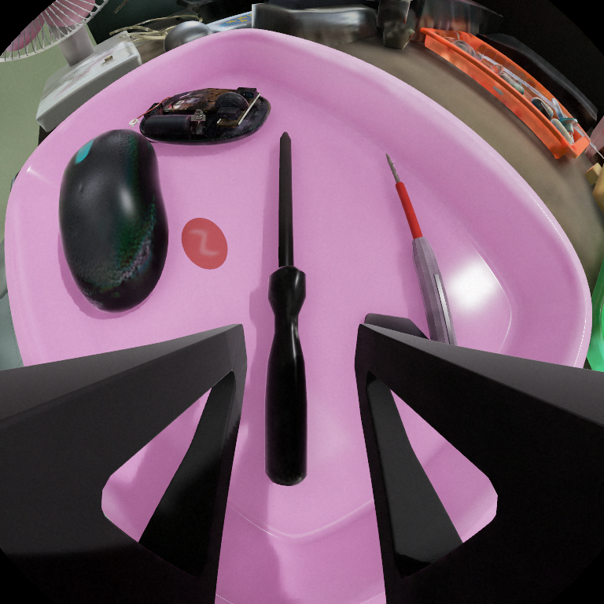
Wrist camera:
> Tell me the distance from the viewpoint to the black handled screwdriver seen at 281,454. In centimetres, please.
8.0 centimetres
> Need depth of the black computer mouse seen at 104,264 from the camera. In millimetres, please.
85 millimetres
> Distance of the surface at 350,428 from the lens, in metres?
0.096 metres
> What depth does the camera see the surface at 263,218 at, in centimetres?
11.8 centimetres
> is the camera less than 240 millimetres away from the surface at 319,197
yes
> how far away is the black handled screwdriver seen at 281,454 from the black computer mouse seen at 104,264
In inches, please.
3.8 inches
